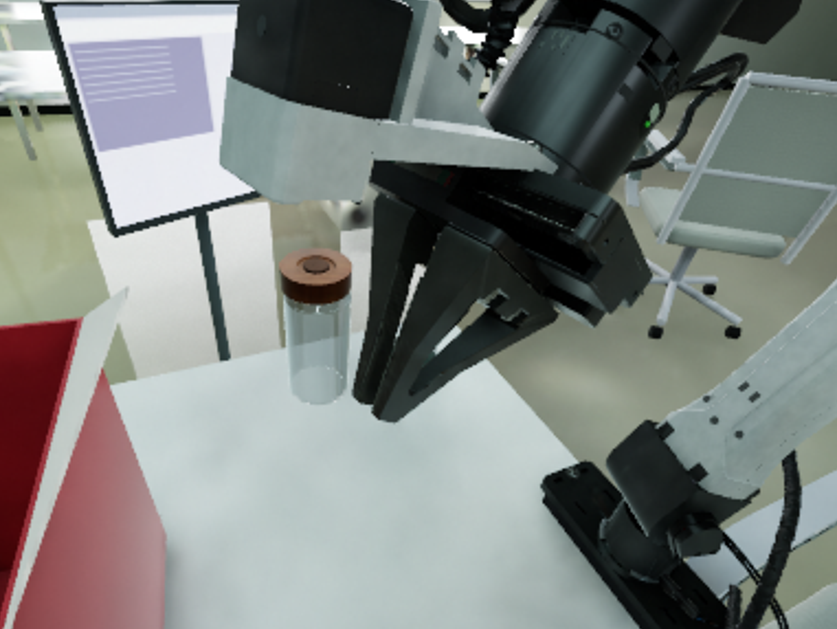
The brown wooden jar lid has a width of 76 millimeters.
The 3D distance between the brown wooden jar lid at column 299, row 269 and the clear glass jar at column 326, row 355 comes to 102 millimeters.
